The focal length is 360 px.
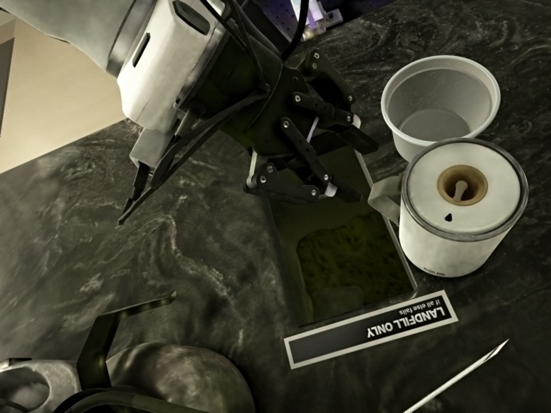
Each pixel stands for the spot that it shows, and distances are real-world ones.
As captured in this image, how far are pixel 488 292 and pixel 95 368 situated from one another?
0.373m

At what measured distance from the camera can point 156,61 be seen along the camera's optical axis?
0.194 metres

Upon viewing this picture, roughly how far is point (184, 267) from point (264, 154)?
263mm

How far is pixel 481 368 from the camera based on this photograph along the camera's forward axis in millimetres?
351

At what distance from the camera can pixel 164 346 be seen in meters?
0.346

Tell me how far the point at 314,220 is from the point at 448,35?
0.612 m

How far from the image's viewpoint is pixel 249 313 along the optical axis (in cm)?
44.0

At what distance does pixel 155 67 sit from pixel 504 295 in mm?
381

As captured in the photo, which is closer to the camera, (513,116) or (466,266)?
(466,266)

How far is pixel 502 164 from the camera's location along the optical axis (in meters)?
0.291

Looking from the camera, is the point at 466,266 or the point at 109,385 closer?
the point at 109,385

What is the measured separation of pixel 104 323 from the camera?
0.312 m

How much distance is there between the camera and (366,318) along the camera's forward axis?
39.9 cm

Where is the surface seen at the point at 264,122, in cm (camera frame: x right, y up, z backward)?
(-0.9, 6.6, -28.8)

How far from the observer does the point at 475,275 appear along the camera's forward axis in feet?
1.261

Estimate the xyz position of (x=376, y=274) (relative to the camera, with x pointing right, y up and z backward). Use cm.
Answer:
(28.0, -18.8, -100.9)

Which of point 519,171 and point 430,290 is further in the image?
point 430,290
